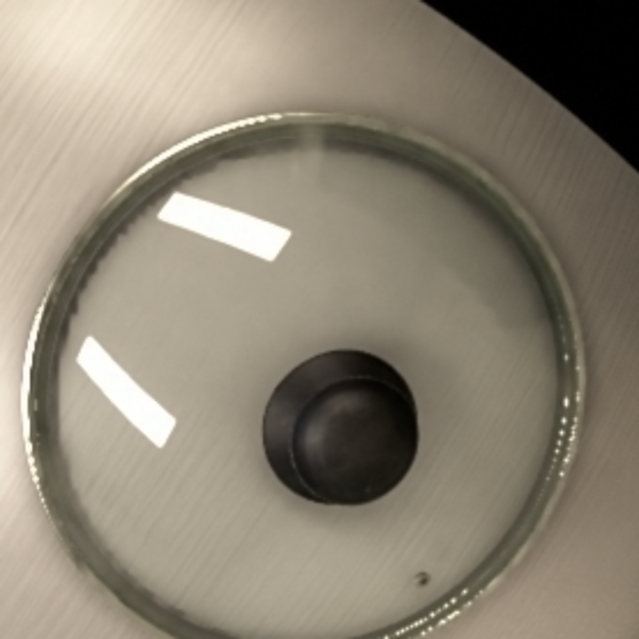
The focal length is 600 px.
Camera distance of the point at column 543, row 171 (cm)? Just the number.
27.0
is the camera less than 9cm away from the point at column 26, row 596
no
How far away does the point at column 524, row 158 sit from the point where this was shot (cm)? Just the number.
26.8
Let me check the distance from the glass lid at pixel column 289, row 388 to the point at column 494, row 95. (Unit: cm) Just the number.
16.8
